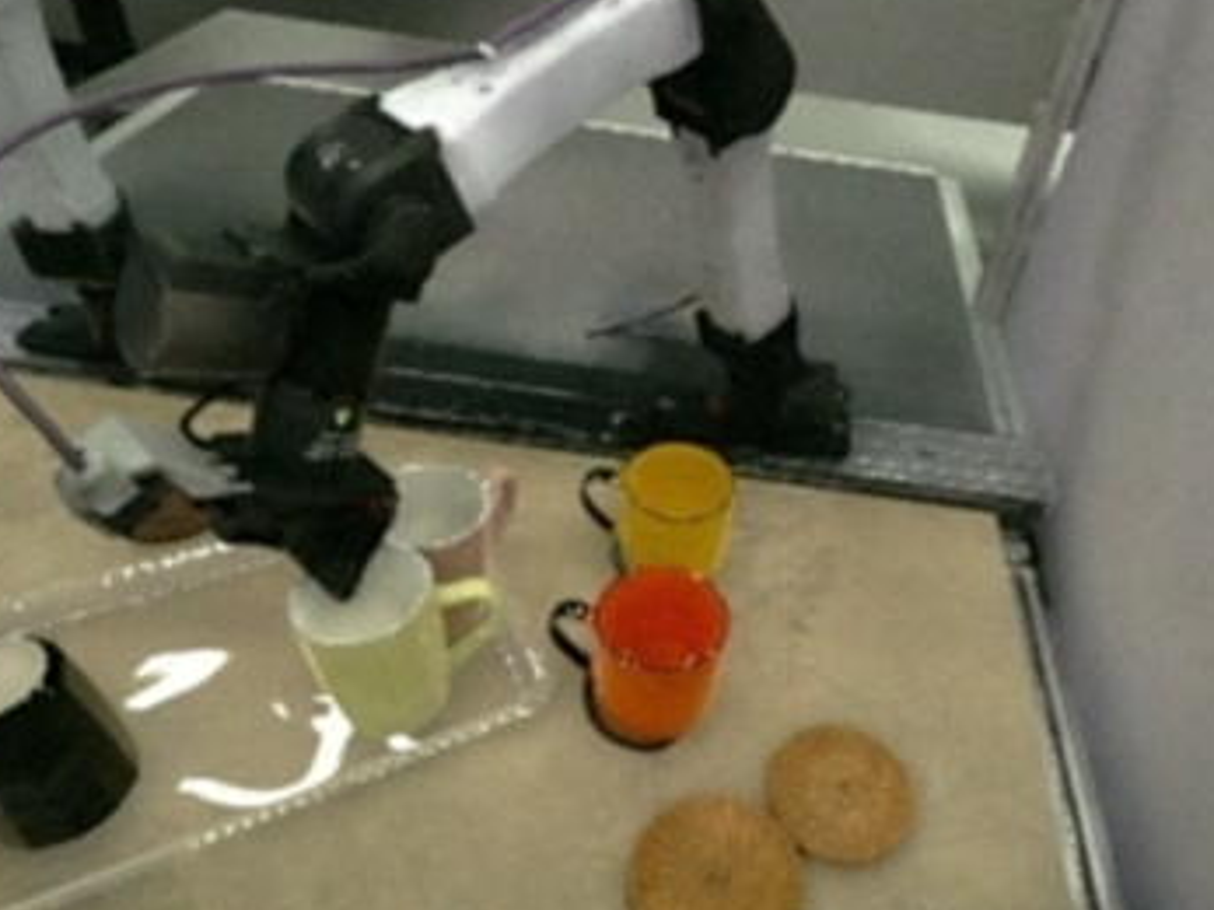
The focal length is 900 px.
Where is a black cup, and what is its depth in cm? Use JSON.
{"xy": [29, 750], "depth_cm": 48.2}
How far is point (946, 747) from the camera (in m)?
0.649
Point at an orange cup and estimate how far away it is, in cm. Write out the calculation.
Pixel: (662, 680)
Endpoints: (615, 577), (690, 727)
Size in pixels = √((690 - 615)² + (727 - 577)²) = 168 px
Actual size ≈ 11.4 cm
Depth = focal length × actual size / size in pixels = 900 × 11.4 / 168 = 61.1 cm
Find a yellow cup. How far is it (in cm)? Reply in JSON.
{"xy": [694, 523], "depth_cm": 67.3}
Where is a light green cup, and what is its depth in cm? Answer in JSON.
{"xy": [372, 649], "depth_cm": 52.5}
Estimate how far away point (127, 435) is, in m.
0.450
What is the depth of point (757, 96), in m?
0.574
